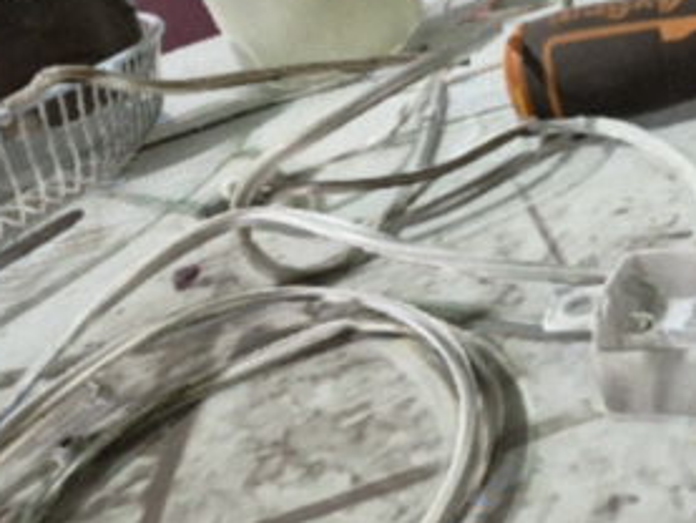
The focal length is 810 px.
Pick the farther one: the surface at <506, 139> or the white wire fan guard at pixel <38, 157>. Checking the surface at <506, 139> against the white wire fan guard at pixel <38, 157>, the farther from the camera turns out to be the white wire fan guard at pixel <38, 157>.
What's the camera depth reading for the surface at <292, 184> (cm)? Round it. The estimated depth of the surface at <292, 184> from the camera is 28 centimetres.
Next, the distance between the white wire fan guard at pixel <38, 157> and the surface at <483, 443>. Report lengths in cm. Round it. The direct distance between the white wire fan guard at pixel <38, 157> and the surface at <483, 443> works out to 46 centimetres.
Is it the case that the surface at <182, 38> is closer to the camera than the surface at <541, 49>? no
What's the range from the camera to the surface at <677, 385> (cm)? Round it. From the lens, the surface at <677, 385> is about 15 centimetres away.
